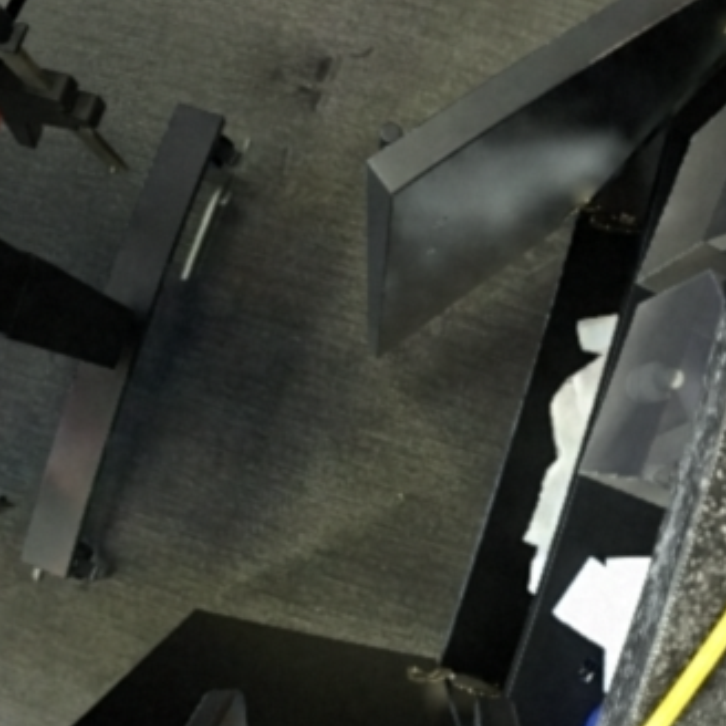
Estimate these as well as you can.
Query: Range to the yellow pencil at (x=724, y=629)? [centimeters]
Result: 29.8 cm
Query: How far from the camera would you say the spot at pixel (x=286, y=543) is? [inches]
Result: 45.2 in
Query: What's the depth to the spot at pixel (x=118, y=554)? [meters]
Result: 1.147 m
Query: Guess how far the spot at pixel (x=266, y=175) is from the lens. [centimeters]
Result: 119.3 cm
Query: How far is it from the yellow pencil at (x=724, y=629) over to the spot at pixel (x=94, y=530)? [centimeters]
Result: 100.0 cm
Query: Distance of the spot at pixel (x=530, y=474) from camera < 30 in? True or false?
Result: false
